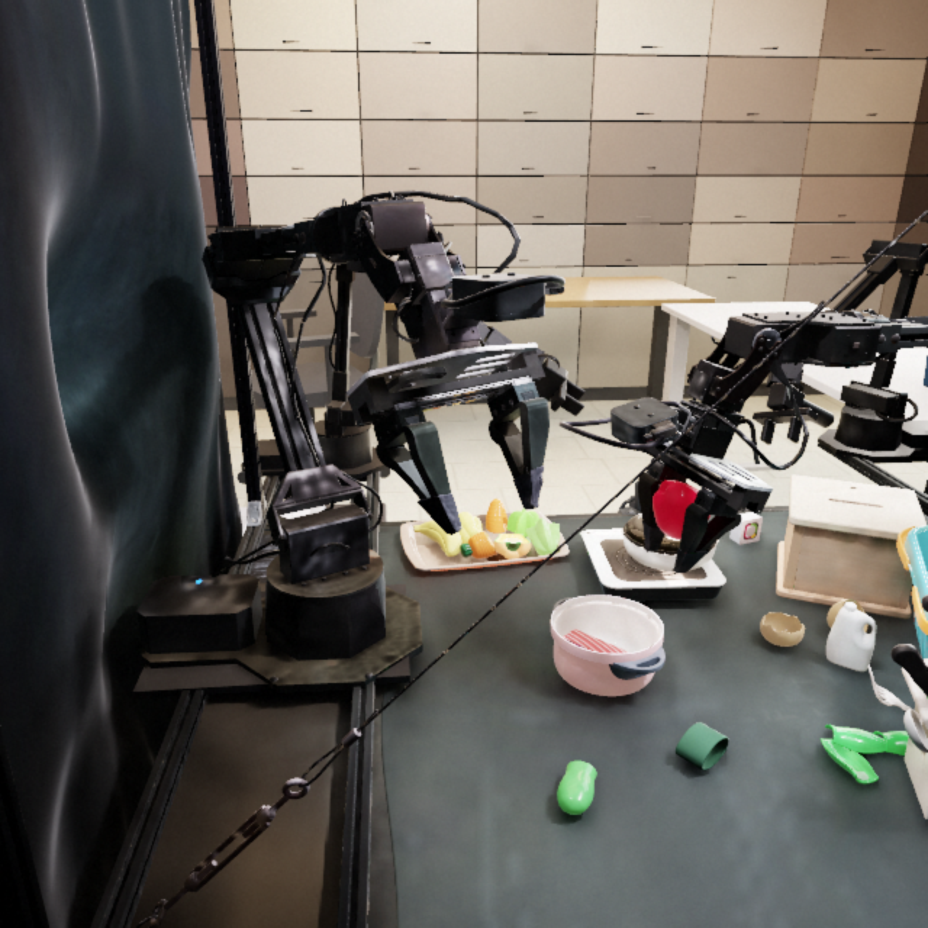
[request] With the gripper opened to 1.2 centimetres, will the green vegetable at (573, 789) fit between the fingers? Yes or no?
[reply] no
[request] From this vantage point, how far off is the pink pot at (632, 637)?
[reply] 84.8 centimetres
